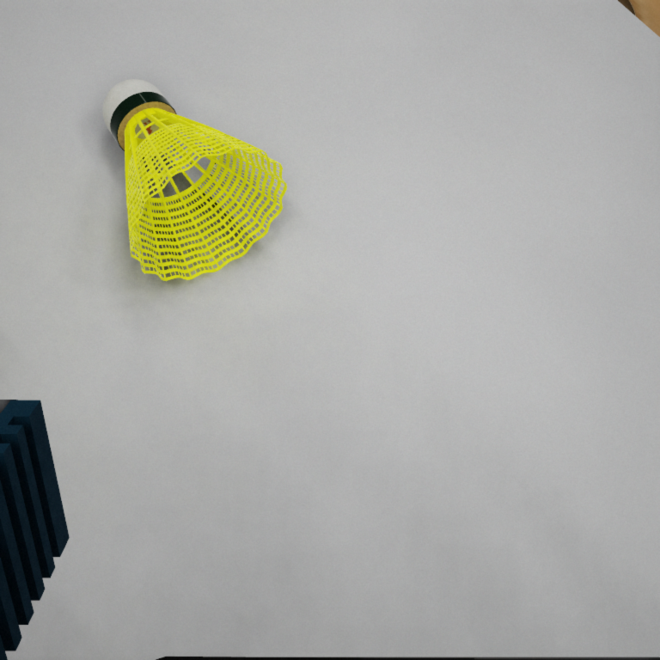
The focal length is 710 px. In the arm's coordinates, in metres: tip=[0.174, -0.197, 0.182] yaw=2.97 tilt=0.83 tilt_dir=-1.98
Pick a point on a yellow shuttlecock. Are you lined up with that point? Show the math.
Yellow shuttlecock: at (156, 122)
Where the gripper would land, going straight down: (228, 539)
Error right in the image ≈ -0.037 m
Error up in the image ≈ 0.148 m
Image right, in the arm's axes = (cos(yaw), sin(yaw)) = (cos(2.97), sin(2.97)) = (-0.985, 0.171)
Image up, in the arm's axes = (-sin(yaw), cos(yaw)) = (-0.171, -0.985)
Move = error right × image right + error up × image up = -0.037 × (-0.985, 0.171) + 0.148 × (-0.171, -0.985) = (0.011, -0.152) m
Goal = tip + move = (0.174, -0.197) + (0.011, -0.152) = (0.185, -0.349) m
Distance to move = √(0.011² + (-0.152)²) = 0.152 m
Lined up (within 0.02 m)? 0.152 ≥ 0.02, so no
